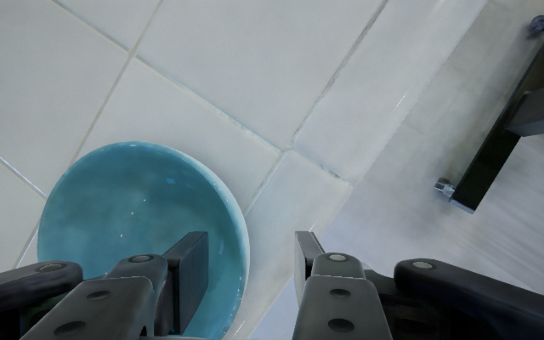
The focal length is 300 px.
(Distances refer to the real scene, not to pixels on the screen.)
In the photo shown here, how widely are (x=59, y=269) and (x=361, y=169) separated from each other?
0.13 m

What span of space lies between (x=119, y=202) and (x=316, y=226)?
0.355 feet

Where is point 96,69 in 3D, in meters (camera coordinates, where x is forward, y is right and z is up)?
(0.187, -0.109, 0.063)

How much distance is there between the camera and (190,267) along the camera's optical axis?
0.305ft

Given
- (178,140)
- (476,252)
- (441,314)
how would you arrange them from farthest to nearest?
(476,252)
(178,140)
(441,314)

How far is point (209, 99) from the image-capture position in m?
0.17

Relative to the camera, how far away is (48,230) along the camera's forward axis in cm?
13.9

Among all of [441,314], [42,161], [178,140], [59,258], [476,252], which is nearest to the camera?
[441,314]

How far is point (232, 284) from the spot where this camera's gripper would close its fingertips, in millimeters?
37

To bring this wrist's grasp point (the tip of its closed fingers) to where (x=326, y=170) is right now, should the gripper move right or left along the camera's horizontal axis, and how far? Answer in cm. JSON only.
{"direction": "right", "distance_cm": 3.6}

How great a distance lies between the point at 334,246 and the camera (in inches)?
41.66

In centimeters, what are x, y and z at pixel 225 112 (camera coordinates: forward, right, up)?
(17.0, -2.6, 3.3)

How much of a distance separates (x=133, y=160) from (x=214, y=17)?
0.302 ft

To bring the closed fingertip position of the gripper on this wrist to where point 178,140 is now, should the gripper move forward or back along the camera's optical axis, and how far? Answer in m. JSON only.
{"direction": "forward", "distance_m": 0.056}

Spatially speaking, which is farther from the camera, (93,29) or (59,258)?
(93,29)

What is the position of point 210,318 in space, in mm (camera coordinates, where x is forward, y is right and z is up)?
(143, -30, -71)

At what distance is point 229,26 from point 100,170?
102mm

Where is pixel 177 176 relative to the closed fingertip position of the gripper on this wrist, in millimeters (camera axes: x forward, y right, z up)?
(41, -43, 31)

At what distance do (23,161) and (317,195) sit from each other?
0.641 feet

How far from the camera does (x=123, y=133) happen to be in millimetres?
184

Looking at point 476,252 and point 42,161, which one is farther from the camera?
point 476,252

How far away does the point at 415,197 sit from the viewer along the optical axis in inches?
39.38

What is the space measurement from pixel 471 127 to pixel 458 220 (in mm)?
302

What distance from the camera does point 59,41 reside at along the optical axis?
19.2 centimetres

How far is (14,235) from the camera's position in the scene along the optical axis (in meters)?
0.20

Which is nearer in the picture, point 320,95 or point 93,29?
point 320,95

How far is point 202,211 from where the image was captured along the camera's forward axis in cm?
16.9
